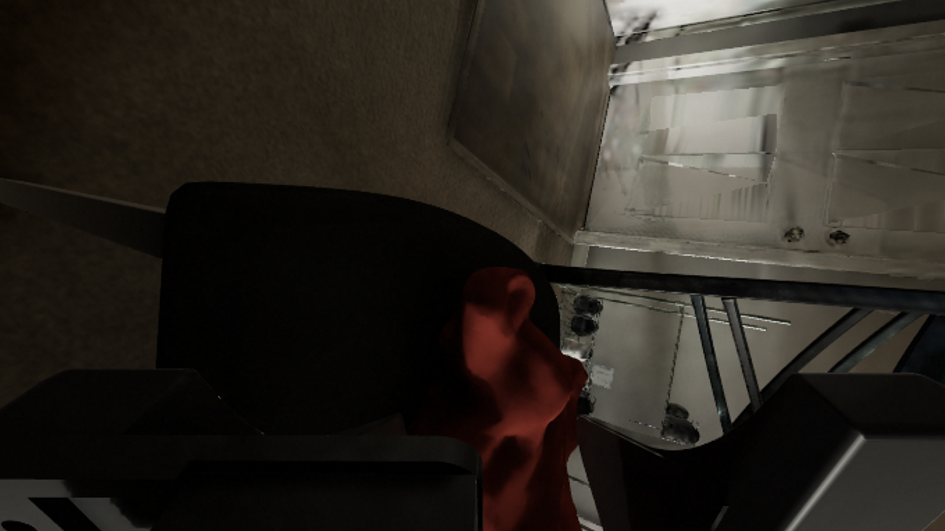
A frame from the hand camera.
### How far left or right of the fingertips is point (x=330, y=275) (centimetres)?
left 7.7 centimetres

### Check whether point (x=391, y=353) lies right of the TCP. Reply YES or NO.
NO

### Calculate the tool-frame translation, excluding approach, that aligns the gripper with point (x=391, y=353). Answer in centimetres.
left 5.9 centimetres / down 1.4 centimetres

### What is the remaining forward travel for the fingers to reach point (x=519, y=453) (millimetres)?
35 millimetres

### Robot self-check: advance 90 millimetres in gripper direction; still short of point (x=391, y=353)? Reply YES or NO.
NO

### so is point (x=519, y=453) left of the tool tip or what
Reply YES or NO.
NO

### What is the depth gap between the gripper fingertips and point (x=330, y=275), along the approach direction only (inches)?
1.9 inches

